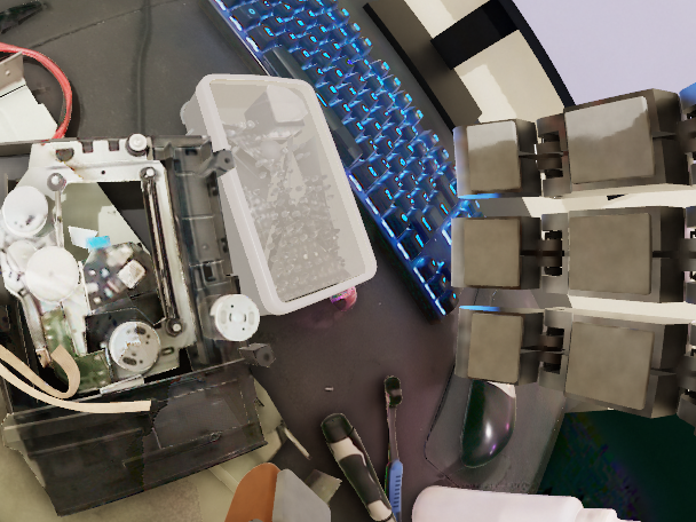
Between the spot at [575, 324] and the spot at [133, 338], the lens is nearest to the spot at [575, 324].
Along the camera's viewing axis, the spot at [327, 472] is 27.4 cm out.
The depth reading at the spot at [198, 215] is 21.9 cm.
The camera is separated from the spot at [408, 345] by 35.6 cm.
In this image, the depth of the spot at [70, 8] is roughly 22.0 cm.
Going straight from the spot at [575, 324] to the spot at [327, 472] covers 21.1 cm.
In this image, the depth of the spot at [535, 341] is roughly 15.5 cm.
